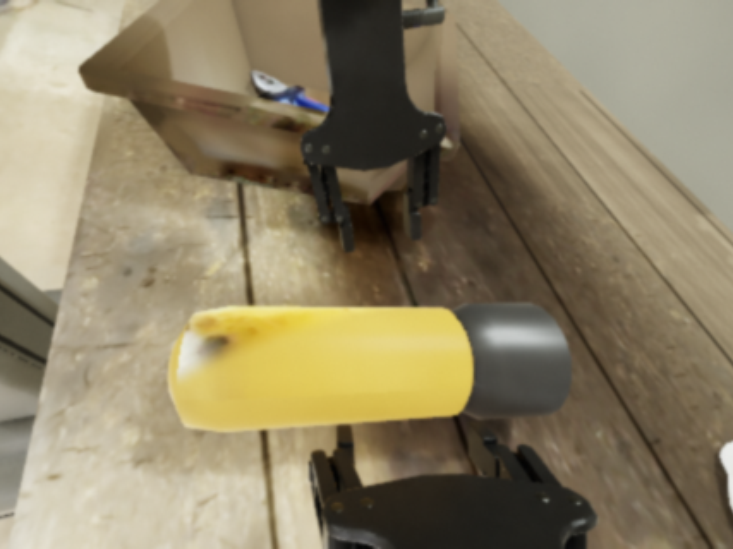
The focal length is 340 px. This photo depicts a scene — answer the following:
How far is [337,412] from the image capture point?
21.5 cm

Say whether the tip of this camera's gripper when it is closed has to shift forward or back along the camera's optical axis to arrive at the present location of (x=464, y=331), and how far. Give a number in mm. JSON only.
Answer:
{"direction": "forward", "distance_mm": 58}

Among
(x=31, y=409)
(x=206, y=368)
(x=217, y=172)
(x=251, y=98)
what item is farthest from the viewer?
(x=31, y=409)

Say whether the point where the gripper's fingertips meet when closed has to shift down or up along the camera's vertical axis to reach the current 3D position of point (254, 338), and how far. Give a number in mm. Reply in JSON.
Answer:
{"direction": "up", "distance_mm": 49}

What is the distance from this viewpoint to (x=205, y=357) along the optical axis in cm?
19.5

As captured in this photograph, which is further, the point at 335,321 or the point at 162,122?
the point at 162,122

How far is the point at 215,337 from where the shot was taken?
201 millimetres

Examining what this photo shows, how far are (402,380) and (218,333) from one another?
0.386 feet

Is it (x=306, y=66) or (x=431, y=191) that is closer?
(x=431, y=191)

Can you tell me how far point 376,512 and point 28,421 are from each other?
0.893 m

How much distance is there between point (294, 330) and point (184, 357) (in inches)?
2.59

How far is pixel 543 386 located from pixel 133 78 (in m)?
0.397

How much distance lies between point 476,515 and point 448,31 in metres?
0.507

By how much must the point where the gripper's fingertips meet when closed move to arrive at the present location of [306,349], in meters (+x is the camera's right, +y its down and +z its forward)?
(-0.061, -0.043, 0.025)

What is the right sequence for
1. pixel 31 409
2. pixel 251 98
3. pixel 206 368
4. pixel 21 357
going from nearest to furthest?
1. pixel 206 368
2. pixel 251 98
3. pixel 21 357
4. pixel 31 409

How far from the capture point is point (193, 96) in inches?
10.87

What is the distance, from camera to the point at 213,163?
38.3 cm

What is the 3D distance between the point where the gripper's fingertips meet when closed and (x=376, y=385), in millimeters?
40

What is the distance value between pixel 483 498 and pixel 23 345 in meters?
0.763

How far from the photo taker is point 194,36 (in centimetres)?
37.5

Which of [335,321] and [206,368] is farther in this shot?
[335,321]

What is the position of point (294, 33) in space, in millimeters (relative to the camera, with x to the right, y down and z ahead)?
(-100, -330, 462)

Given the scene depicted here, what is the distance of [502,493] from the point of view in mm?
121

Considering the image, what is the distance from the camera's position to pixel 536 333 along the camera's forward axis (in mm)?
243

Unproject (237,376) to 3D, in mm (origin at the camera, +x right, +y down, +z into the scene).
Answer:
(-76, 60, 195)

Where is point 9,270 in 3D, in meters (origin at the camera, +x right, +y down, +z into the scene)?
(-0.605, -0.006, 0.542)

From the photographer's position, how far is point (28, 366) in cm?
55.9
